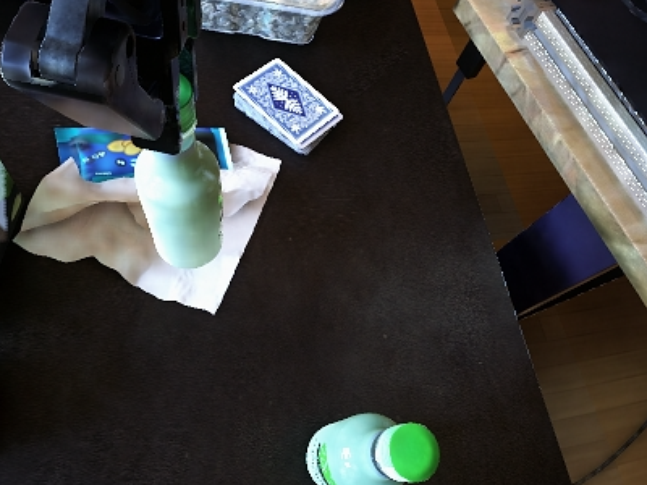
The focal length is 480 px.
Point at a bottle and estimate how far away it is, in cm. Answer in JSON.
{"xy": [173, 209], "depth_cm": 26.7}
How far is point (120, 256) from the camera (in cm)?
38.8
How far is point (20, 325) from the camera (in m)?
0.362
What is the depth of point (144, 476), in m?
0.339
